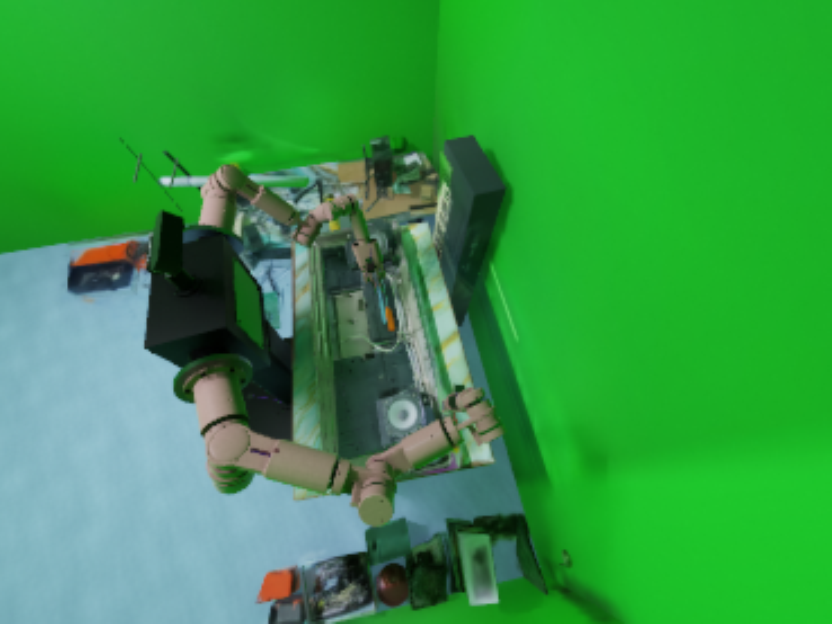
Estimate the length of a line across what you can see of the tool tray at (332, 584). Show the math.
True size ≈ 31.1 cm
Edges: (302, 595), (373, 582)
Apparent size = √((373 − 302)² + (595 − 582)²) = 72 px
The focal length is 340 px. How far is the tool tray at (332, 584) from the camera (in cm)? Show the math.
Distance from the camera = focal length × true size ÷ apparent size = 340 × 31.1 ÷ 72 = 146.9 cm
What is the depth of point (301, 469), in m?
0.63
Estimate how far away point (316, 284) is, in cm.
131.5
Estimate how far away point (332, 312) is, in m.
1.30
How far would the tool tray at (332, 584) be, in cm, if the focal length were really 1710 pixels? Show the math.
Distance from the camera = focal length × true size ÷ apparent size = 1710 × 31.1 ÷ 72 = 738.6 cm
